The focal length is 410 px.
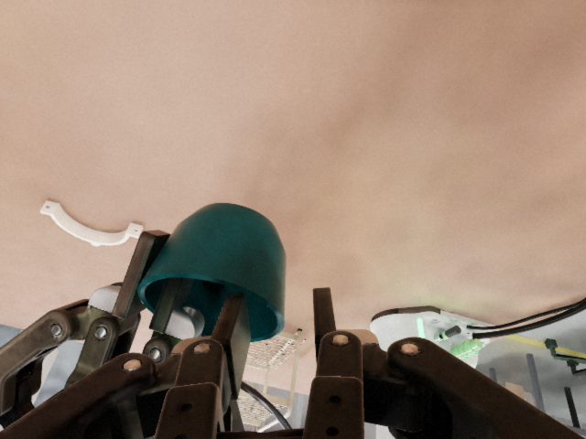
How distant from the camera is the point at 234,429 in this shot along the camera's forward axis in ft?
0.591

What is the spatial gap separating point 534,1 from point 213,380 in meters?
0.367

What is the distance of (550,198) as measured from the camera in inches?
19.23

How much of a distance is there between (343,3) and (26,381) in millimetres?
339

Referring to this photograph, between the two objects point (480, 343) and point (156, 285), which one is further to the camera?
point (480, 343)

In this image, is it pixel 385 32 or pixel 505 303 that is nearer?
pixel 385 32

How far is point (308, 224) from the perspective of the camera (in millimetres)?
595

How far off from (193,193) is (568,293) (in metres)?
0.596

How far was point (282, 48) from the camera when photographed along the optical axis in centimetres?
38.0

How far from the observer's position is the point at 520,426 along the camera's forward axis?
82 mm

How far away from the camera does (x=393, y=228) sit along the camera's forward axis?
1.884ft

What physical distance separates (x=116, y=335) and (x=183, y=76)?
0.317 metres

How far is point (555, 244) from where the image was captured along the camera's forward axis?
555 mm

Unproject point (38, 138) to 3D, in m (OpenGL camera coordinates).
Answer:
(-0.324, 0.103, -0.524)

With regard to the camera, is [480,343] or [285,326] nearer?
[480,343]

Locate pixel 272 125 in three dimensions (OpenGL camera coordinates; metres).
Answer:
(-0.023, 0.104, -0.456)

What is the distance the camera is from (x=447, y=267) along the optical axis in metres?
0.635

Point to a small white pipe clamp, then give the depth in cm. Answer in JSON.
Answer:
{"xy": [61, 219], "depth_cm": 64.7}

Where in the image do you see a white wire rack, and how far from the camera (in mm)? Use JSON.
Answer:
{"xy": [287, 404], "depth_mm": 813}
